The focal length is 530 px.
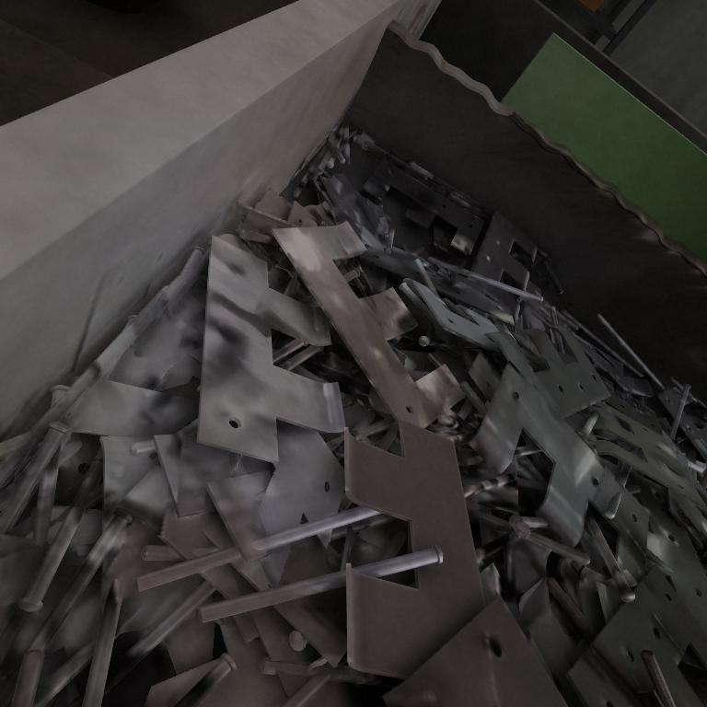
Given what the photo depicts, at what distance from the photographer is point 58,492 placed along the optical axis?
0.15m

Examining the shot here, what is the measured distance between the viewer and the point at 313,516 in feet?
0.52

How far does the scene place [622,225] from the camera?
1.376ft

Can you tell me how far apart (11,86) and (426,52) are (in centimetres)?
107.7

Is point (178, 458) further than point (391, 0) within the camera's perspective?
No

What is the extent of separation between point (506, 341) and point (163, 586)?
7.24 inches

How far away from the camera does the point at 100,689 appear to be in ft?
0.38

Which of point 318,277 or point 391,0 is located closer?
point 318,277

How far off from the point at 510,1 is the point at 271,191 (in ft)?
1.97

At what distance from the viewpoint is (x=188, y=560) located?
14.0 cm

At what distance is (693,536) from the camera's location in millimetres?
266

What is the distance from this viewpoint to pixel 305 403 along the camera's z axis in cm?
18.2

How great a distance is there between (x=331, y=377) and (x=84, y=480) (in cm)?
10.3

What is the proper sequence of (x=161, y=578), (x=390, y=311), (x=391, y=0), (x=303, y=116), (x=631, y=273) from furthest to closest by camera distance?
(x=631, y=273) > (x=391, y=0) > (x=303, y=116) > (x=390, y=311) > (x=161, y=578)

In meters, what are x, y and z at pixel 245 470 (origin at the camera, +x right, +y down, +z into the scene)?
(-0.034, 0.037, 0.168)

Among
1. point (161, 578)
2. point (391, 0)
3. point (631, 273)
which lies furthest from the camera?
point (631, 273)

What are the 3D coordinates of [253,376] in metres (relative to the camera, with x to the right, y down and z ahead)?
(-0.033, 0.008, 0.174)

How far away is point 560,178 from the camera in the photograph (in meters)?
0.41

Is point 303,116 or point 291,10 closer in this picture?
point 291,10

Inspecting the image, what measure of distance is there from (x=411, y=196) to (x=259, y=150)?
0.22 meters

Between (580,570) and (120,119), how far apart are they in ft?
0.70

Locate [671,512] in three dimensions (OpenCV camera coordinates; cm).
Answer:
(15.9, 8.0, 26.7)

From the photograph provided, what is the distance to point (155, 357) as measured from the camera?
0.601 feet
